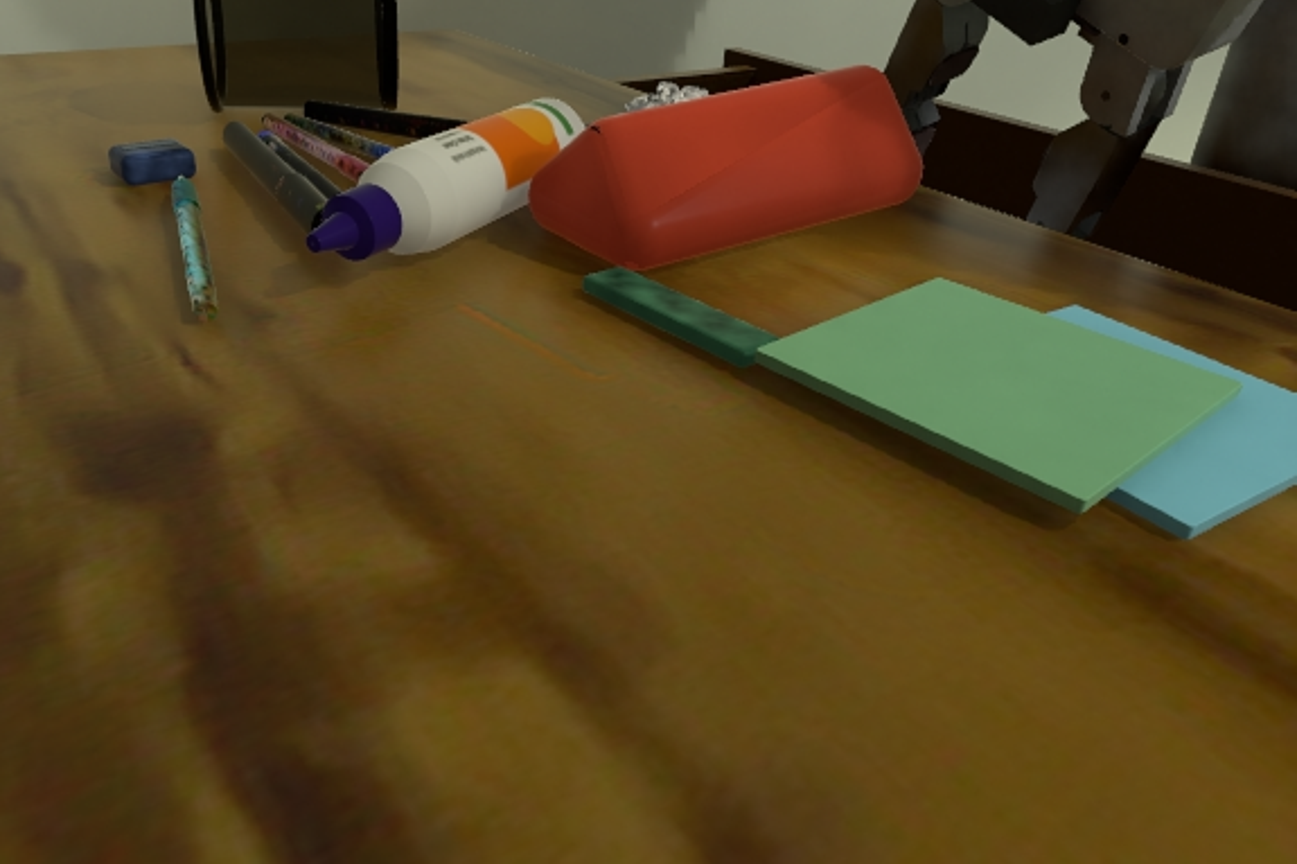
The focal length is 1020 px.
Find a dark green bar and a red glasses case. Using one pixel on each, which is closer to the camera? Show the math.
Dark green bar: pixel (738, 334), depth ≈ 30.0 cm
Red glasses case: pixel (781, 131), depth ≈ 38.6 cm
Compare the depths: 30.0 < 38.6
Closer: dark green bar
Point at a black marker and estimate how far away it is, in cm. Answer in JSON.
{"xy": [256, 150], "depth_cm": 42.1}
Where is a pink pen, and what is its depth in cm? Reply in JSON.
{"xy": [312, 143], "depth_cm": 46.0}
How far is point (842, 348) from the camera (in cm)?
29.1
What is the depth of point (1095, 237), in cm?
65.4
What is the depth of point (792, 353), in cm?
28.7
